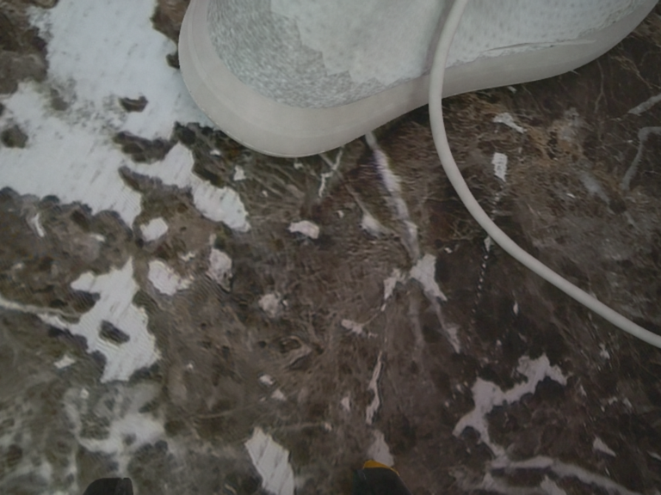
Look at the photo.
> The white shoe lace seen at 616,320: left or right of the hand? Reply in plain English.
Right, that's it.
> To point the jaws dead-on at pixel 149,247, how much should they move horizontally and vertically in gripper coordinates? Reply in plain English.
To line the gripper up with pixel 149,247 in its own frame, it should move 0.028 m to the left and 0.040 m down.
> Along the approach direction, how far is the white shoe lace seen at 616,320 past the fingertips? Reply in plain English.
0.146 m or so.
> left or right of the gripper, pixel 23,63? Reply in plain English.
Left.
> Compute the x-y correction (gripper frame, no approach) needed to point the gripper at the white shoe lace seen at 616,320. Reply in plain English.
It's 0.147 m to the right and 0.080 m down in the gripper's frame.
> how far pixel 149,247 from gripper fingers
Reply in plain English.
0.146 m.
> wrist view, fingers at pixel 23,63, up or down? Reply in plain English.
Nudge it up.
